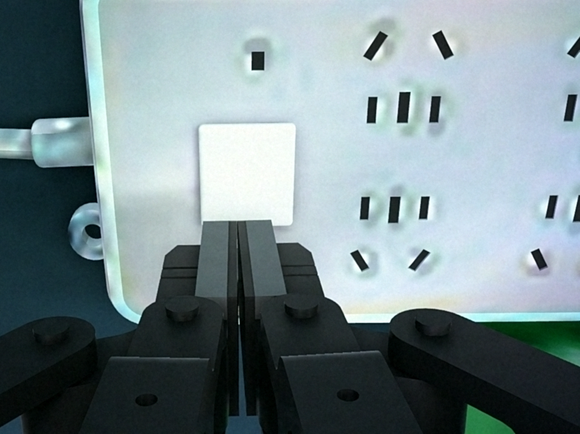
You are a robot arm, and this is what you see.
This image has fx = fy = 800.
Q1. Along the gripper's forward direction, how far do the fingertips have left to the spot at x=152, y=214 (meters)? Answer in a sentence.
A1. The fingertips would come level with the spot at x=152, y=214 after a forward move of 0.04 m.

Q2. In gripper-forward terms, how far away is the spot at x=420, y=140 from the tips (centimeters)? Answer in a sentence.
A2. Moving straight along its axis, the tool tip reaches the level of the spot at x=420, y=140 after 3 cm.

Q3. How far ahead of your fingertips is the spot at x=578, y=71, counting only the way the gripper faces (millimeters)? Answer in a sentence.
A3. For the fingertips to be even with the spot at x=578, y=71, the arm must advance 32 mm.

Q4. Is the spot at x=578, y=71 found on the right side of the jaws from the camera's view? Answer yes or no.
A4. Yes.

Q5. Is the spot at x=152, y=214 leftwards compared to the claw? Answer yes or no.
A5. Yes.

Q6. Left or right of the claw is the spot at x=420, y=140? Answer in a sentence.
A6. In the photo, the spot at x=420, y=140 is found to the right of the gripper.

